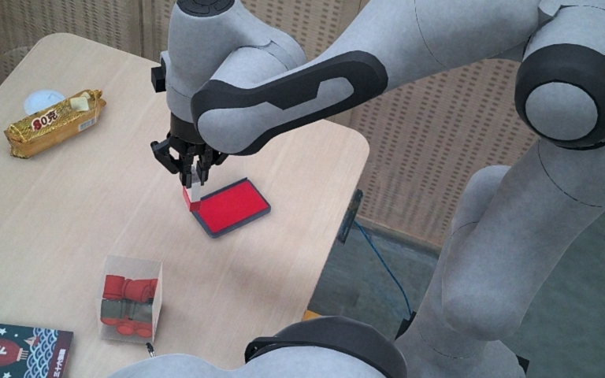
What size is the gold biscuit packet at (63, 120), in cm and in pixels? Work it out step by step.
True size ≈ 20.0 cm
Edge pixels: (9, 146), (105, 101)
Apparent size = √((105 - 9)² + (146 - 101)²) = 106 px
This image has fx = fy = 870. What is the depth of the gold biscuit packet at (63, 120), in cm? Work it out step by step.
Depth = focal length × true size / apparent size = 870 × 20.0 / 106 = 164.2 cm
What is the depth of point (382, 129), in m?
2.139
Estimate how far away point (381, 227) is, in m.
2.396
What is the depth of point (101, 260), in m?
1.434
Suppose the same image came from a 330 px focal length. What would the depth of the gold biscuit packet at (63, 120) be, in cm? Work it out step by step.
Depth = focal length × true size / apparent size = 330 × 20.0 / 106 = 62.3 cm
